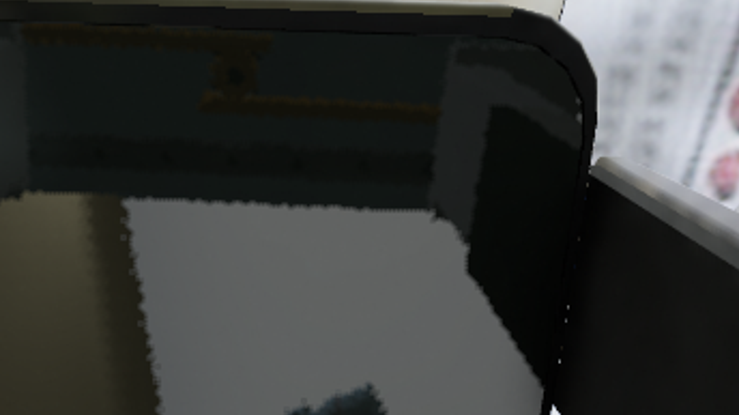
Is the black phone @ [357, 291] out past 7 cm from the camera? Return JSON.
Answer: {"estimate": true}
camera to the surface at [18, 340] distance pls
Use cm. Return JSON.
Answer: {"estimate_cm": 8.5}
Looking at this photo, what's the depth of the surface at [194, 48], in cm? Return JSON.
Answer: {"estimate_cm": 7.8}
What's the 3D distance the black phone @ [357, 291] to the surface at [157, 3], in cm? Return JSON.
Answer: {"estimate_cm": 3.8}
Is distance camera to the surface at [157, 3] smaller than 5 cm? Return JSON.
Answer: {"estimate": false}
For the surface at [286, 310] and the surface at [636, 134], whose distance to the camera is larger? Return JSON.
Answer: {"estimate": "surface at [636, 134]"}
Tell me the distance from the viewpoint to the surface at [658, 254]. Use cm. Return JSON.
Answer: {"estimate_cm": 7.7}
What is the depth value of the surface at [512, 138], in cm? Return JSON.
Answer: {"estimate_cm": 8.6}
